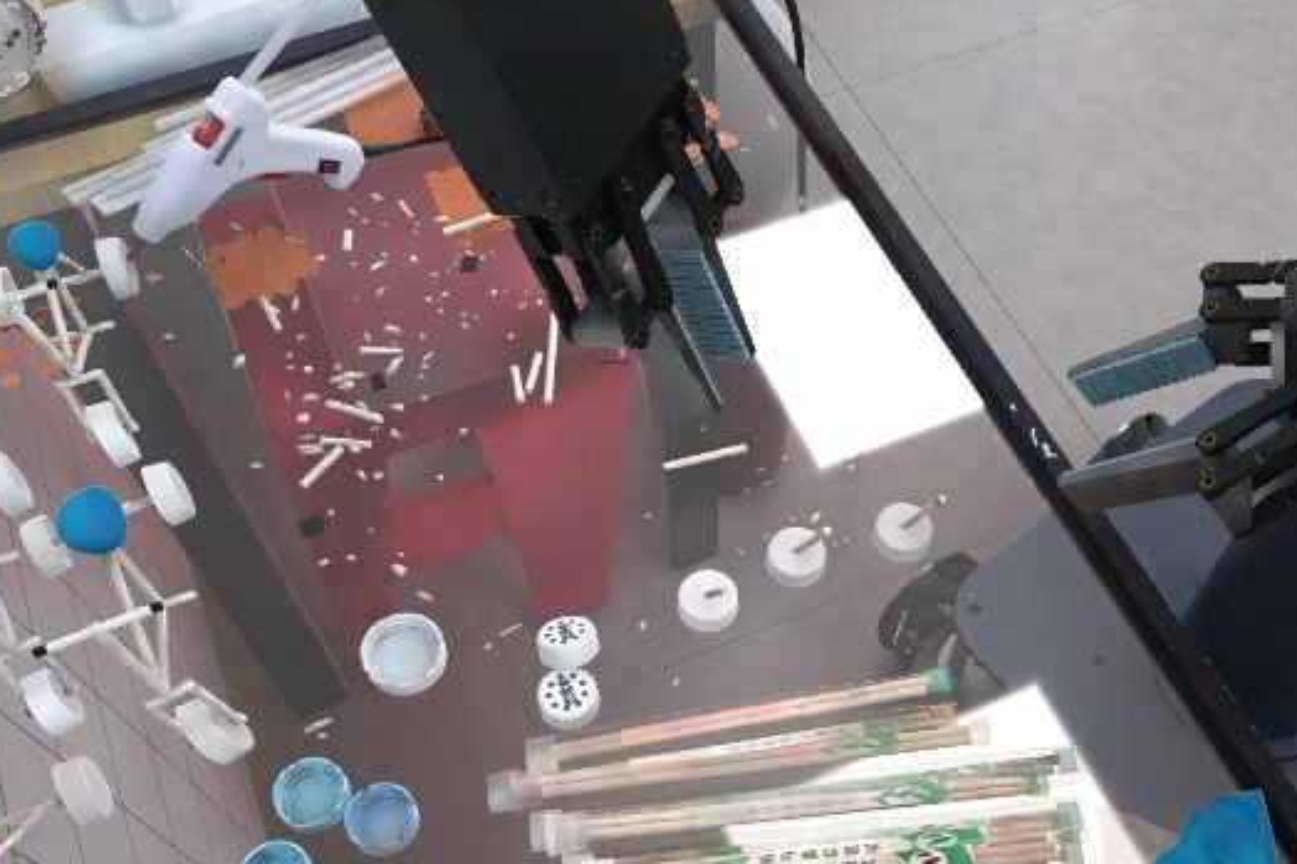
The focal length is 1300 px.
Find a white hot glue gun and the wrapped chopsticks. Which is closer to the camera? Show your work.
White hot glue gun: at (189, 177), depth: about 71.6 cm
Wrapped chopsticks: at (788, 701), depth: about 62.5 cm
Depths: 62.5 < 71.6
Answer: wrapped chopsticks
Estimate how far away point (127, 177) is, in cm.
78.4
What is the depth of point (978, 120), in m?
1.97
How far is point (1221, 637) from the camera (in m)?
1.10
